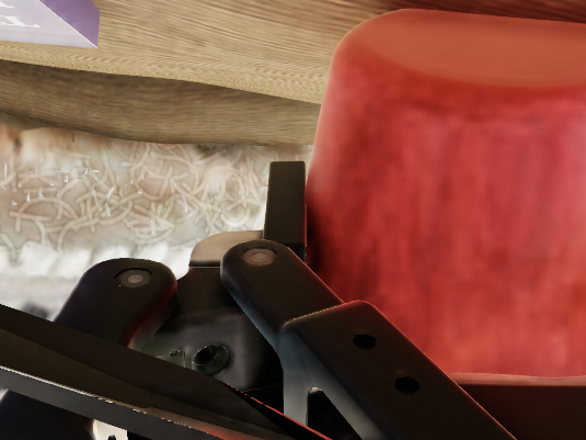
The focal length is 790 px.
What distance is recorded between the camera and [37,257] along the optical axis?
0.380 meters

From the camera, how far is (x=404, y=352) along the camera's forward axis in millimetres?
94

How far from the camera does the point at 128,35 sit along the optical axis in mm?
219

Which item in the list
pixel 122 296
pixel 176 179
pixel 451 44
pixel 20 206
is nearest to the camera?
pixel 122 296

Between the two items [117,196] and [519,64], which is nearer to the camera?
[519,64]

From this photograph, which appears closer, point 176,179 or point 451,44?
point 451,44

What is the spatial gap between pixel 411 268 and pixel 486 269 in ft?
0.038

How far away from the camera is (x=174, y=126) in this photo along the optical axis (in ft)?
1.301

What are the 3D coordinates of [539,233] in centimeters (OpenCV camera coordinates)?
(3.7, 0.2, 11.8)

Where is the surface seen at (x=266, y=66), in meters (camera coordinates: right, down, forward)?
(-0.008, -0.045, 0.232)

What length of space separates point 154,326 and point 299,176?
5.3 centimetres

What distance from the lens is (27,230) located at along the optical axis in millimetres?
375

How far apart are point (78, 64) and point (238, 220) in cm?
15.8

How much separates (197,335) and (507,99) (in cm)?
5.7

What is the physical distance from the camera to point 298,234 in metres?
0.134

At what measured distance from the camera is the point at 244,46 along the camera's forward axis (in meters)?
0.205

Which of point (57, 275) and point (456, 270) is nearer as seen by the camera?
point (456, 270)

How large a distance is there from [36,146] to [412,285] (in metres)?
0.296

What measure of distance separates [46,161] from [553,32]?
0.293 meters

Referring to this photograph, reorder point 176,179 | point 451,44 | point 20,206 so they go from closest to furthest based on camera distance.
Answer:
point 451,44 → point 20,206 → point 176,179

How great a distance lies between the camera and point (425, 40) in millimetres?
134

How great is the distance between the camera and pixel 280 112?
1.319 feet

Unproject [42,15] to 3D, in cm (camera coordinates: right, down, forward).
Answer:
(-5.3, -4.3, 16.6)
